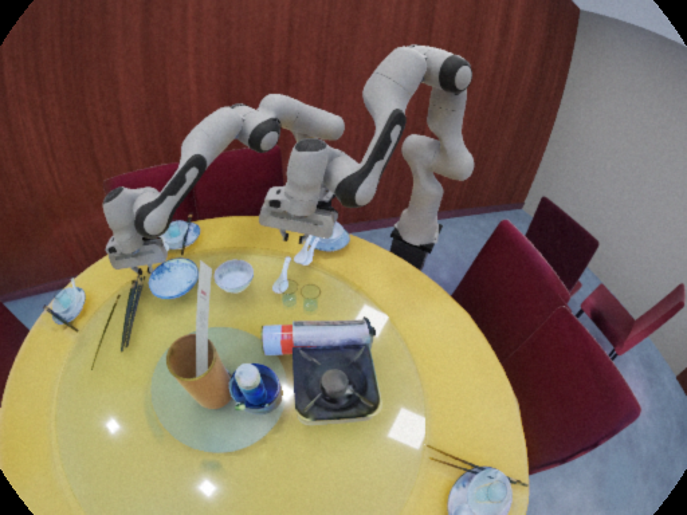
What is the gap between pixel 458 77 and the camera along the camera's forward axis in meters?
0.520

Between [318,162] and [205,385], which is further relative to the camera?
[318,162]

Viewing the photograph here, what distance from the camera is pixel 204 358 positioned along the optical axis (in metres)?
0.462

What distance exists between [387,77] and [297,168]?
0.295 meters

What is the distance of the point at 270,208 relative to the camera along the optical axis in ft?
2.202

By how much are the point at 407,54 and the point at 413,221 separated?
1.962ft

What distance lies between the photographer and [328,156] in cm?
60.8

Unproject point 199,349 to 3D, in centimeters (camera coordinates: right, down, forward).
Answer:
(-27.4, 17.5, 46.0)

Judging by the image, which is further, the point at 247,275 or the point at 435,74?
the point at 247,275

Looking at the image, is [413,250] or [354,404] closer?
[354,404]

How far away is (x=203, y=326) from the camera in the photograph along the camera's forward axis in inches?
17.58

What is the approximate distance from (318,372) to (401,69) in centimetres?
68.6

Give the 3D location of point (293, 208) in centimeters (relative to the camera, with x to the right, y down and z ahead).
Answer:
(-12.1, -11.7, 65.2)

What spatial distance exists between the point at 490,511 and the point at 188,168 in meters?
1.057

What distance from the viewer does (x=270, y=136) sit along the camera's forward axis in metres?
0.729

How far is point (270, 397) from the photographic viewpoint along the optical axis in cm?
53.1

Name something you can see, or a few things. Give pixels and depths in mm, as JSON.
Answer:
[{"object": "white paper sleeve", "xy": [204, 306], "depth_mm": 437}, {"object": "portable gas stove", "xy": [337, 396], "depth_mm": 501}, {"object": "brown bamboo holder", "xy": [177, 360], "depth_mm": 448}, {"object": "blue bottle", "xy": [260, 397], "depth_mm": 502}]

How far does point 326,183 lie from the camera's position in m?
0.647
